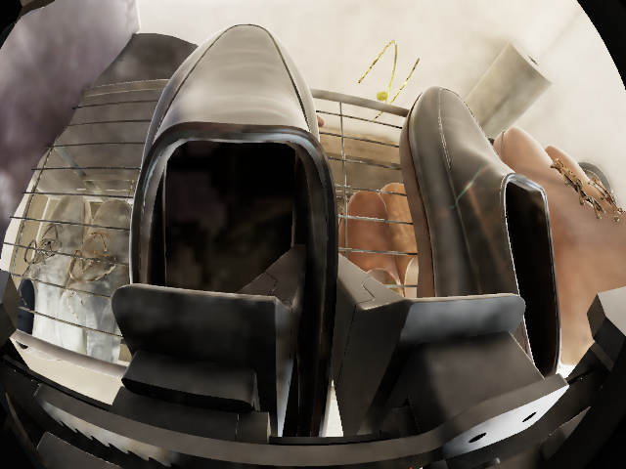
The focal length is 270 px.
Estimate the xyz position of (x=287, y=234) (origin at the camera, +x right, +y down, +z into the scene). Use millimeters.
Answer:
(-14, 0, 144)

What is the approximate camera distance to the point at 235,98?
106mm

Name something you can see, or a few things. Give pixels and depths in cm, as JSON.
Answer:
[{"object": "shoe rack", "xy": [92, 178], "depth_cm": 38.7}]

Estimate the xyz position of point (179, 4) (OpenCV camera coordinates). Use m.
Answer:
(-0.235, -0.405, 0.316)

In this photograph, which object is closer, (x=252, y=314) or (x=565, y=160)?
(x=252, y=314)

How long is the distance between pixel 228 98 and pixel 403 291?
321 millimetres

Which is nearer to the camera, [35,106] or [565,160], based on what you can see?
[35,106]

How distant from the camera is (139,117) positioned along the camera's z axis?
355 millimetres

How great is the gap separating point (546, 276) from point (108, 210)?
0.510 metres

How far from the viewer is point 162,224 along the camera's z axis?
0.106m

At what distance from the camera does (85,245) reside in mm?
295

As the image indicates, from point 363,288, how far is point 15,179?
325mm

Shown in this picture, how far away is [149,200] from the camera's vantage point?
71mm

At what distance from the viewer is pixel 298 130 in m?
0.074

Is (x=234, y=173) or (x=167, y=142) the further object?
(x=234, y=173)

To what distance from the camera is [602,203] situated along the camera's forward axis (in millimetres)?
204

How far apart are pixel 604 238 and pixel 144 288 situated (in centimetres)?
29.8

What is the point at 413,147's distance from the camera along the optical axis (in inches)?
8.83
